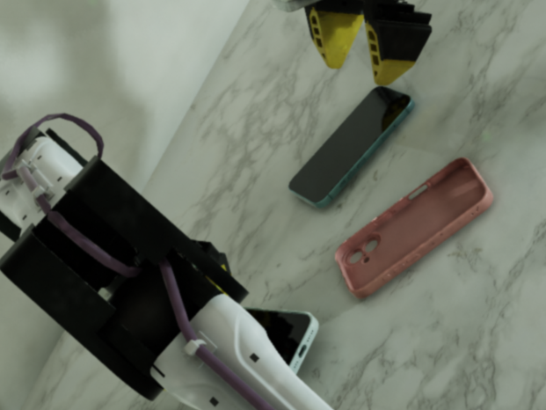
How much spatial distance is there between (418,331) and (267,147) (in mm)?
405

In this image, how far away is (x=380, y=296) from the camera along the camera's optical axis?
0.992m

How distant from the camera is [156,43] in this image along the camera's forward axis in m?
1.445

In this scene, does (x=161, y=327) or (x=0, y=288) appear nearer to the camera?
(x=161, y=327)

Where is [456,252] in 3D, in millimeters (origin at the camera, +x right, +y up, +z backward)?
(156, -40, -966)

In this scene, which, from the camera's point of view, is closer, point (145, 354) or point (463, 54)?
point (145, 354)

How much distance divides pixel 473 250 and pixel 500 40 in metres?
0.267

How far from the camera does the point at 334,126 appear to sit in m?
1.219

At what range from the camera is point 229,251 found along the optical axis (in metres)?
1.195

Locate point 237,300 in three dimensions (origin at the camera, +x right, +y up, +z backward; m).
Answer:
(-0.021, -0.058, -0.694)

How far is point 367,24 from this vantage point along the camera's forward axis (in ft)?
3.489

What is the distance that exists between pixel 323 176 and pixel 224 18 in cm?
45.3

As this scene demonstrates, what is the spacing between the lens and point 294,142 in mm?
1251

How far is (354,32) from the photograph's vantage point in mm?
1178

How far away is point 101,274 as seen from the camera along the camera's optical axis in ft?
2.317

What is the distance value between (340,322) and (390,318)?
5.7cm

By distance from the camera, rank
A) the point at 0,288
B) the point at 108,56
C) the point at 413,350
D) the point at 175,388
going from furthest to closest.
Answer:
the point at 108,56 → the point at 0,288 → the point at 413,350 → the point at 175,388
